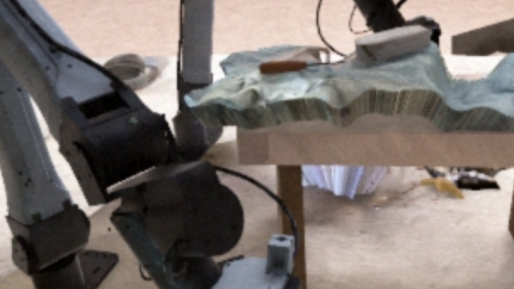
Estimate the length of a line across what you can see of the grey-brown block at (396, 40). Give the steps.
Physical size ≈ 9.0 cm
Edge pixels: (355, 52), (430, 32)
Apparent size = sqrt((430 - 355)^2 + (52 - 32)^2) = 78 px
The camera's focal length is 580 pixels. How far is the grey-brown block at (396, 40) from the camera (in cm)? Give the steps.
Depth = focal length * physical size / apparent size = 580 * 9.0 / 78 = 66.9 cm
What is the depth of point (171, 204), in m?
0.445
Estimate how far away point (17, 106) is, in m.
0.631
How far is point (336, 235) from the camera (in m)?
0.889
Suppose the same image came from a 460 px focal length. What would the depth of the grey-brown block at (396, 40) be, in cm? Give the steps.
Depth = focal length * physical size / apparent size = 460 * 9.0 / 78 = 53.1 cm
